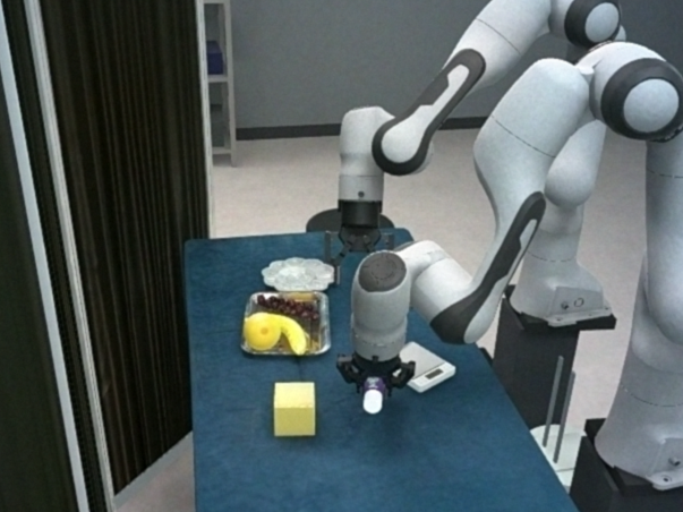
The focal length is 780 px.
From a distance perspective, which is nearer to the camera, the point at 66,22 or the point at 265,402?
the point at 265,402

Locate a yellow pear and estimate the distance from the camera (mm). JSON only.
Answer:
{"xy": [265, 331], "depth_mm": 1590}

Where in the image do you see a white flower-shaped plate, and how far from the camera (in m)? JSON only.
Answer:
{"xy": [284, 280], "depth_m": 1.893}

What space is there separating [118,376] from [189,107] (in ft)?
2.388

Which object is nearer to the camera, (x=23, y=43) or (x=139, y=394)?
(x=23, y=43)

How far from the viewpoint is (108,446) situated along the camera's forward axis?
2.070 m

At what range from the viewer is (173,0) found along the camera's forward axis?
73.74 inches

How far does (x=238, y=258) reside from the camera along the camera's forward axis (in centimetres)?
199.8

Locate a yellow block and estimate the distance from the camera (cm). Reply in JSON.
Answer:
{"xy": [295, 420], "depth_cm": 137.7}

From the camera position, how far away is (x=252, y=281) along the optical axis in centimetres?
189.4

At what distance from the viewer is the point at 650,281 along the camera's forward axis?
1.153m

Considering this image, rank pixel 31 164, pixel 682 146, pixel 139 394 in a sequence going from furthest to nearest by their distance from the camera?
1. pixel 139 394
2. pixel 682 146
3. pixel 31 164

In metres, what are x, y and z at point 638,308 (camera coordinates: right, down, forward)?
(0.478, 0.085, 1.263)

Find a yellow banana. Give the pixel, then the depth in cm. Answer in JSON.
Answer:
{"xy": [299, 348], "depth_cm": 157.6}

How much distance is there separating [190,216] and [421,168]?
876 millimetres

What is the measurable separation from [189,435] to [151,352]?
0.390 m

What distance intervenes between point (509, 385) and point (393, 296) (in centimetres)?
81.4

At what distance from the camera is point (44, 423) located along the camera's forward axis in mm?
658

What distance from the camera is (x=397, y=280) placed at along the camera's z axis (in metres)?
1.109

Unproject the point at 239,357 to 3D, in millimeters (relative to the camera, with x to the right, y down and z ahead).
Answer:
(-211, 210, 1607)

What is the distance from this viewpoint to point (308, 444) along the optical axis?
4.504ft
